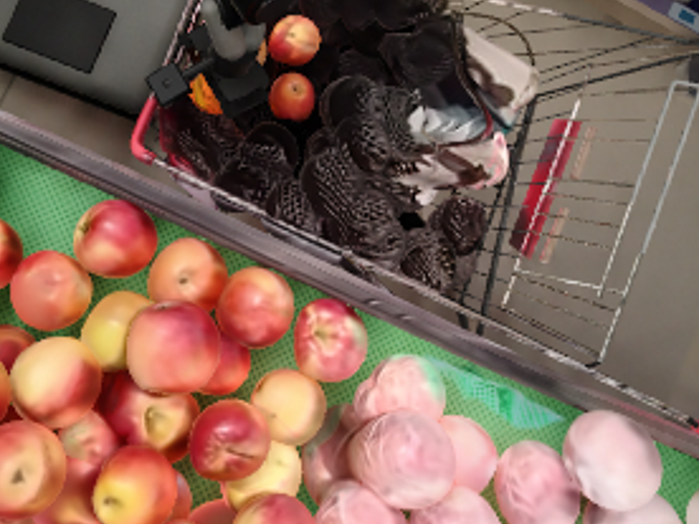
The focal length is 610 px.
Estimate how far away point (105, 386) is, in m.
0.56
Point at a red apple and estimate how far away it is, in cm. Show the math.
Position in the image: (264, 315)
Edge pixels: (238, 342), (273, 272)
Span in the image = sqrt((273 - 238)^2 + (342 - 272)^2) = 78 px
Actual span ≈ 7.4 cm
Distance = focal length * actual span / span in the image = 610 * 7.4 / 78 = 57.9 cm
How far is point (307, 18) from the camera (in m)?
0.94
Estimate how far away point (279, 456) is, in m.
0.56
